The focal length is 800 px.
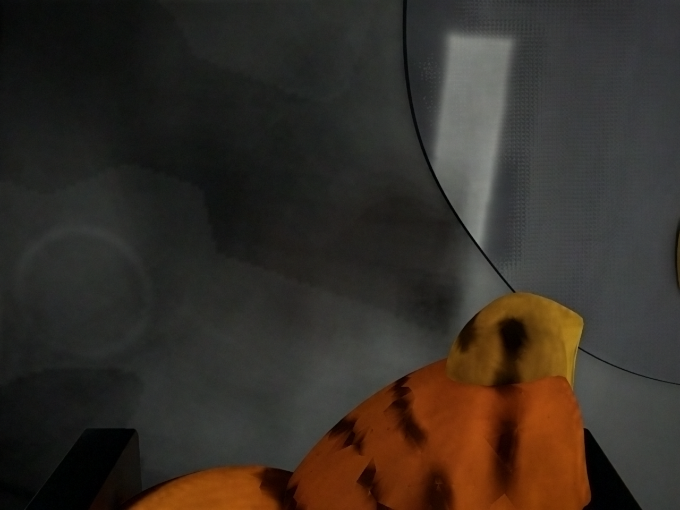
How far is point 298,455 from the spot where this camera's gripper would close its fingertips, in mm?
66

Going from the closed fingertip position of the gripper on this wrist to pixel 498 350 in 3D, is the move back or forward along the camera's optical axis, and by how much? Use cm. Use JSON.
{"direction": "back", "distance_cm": 2.3}

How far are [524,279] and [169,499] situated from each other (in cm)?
9.4

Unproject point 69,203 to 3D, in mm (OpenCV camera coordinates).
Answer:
(-56, -11, 164)

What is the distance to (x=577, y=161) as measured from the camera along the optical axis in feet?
0.52

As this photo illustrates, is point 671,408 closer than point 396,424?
No

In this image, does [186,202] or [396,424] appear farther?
[186,202]

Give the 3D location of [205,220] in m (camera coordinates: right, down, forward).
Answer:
(-0.028, -0.007, 0.164)

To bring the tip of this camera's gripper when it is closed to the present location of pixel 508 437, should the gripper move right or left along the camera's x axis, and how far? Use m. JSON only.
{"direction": "right", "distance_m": 0.019}

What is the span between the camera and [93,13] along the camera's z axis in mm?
154

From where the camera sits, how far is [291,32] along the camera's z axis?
0.15 m

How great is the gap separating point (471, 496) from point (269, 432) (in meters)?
0.10

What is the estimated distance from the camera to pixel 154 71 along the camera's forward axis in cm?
15.7

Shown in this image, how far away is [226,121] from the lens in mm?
159

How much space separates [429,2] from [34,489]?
136 millimetres

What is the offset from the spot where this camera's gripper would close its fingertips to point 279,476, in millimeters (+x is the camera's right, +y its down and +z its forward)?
(-7, -3, -11)

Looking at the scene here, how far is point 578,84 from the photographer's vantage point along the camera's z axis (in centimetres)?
15.5

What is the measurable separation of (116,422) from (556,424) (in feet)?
0.38

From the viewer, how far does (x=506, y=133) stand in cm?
15.8

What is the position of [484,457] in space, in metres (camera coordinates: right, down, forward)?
(0.015, 0.021, 0.084)

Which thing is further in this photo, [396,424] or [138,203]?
[138,203]

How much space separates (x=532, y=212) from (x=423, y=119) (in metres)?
0.03

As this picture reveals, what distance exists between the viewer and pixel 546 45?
0.15 m

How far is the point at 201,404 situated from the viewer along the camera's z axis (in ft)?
0.57
